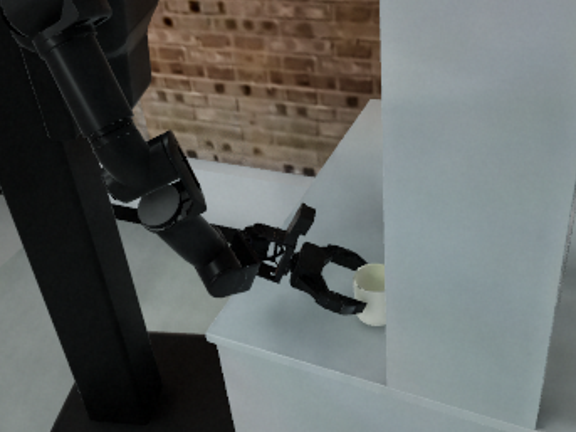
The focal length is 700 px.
What's the range from the camera to the surface at (267, 296)? A rough figure will do. Use a full sentence.
=> Relative to the camera, the surface at (267, 296) sits at a depth of 1.5 meters.
How much further away from here is the surface at (32, 343) than the surface at (187, 382)? A rough figure will do. Use a full sentence.
=> Taking the surface at (187, 382) as the reference, the surface at (32, 343) is farther away by 0.5 meters.
For this image, determine the depth of the surface at (274, 125). A rough figure will do. Use a full sentence.
=> The camera is separated from the surface at (274, 125) by 2.5 meters.
What's the 3D distance the surface at (277, 34) to the surface at (274, 234)? A rough figure will do. Use a full sentence.
=> The surface at (274, 234) lies at a distance from the surface at (277, 34) of about 1.1 meters.
Which is the more faraway one, the surface at (274, 234) or the surface at (120, 246)? Use a full sentence.
=> Given the surface at (274, 234) and the surface at (120, 246), the farther one from the lens is the surface at (120, 246).
i need the depth for the surface at (277, 34)
A rough figure will do. Use a full sentence.
=> Along the camera's viewing axis, the surface at (277, 34) is 2.3 meters out.
Using depth, how far is the surface at (187, 382) from the surface at (274, 125)? A rough figure will do. Use a full sentence.
=> The 3D distance between the surface at (187, 382) and the surface at (274, 125) comes to 1.0 meters.
